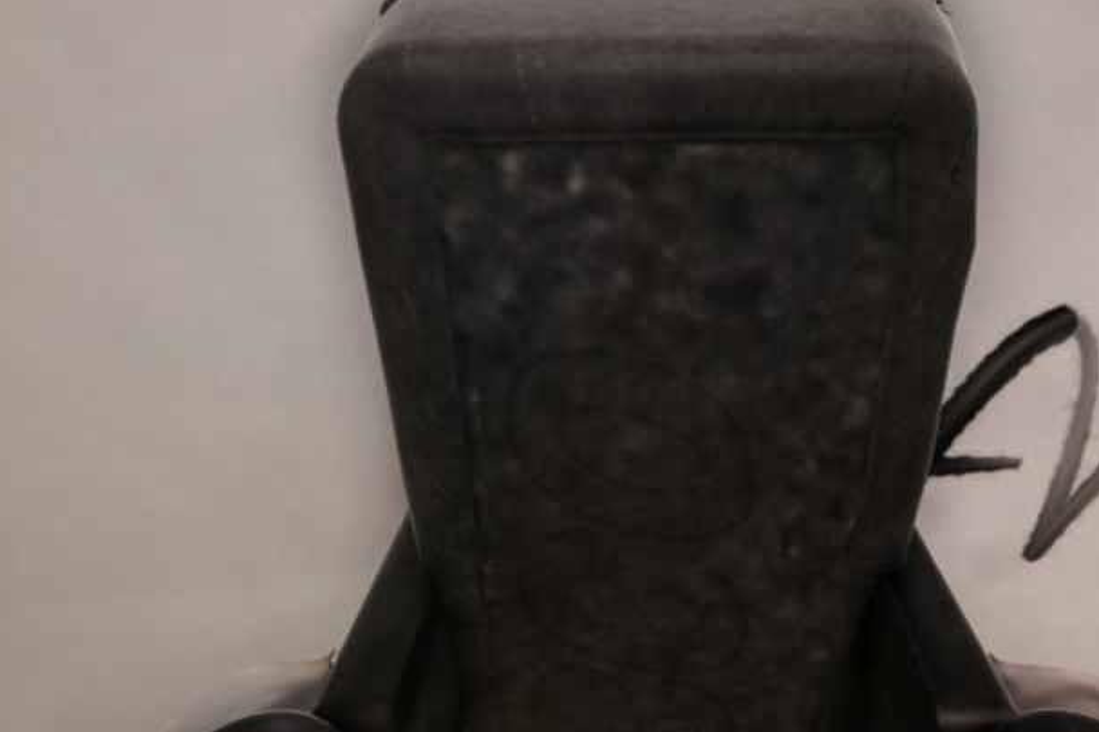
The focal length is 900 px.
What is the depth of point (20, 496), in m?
0.111
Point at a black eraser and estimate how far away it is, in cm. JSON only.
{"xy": [711, 279], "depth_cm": 6.9}
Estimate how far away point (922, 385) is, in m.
0.074
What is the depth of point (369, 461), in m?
0.111
